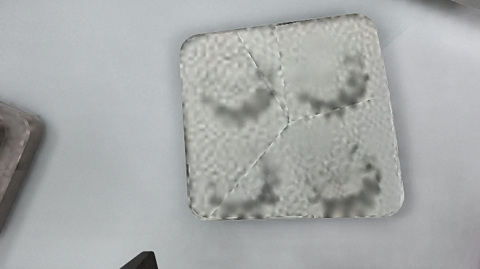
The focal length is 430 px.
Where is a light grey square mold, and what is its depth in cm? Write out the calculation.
Position in the image: (308, 151)
Edge pixels: (183, 126), (392, 114)
Size in pixels = √((392 − 183)² + (126 − 114)²) = 209 px
True size ≈ 7.8 cm
Distance = focal length × true size ÷ size in pixels = 430 × 7.8 ÷ 209 = 16.0 cm
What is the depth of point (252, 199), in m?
0.16
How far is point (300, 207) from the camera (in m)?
0.16
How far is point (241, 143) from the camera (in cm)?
16.0
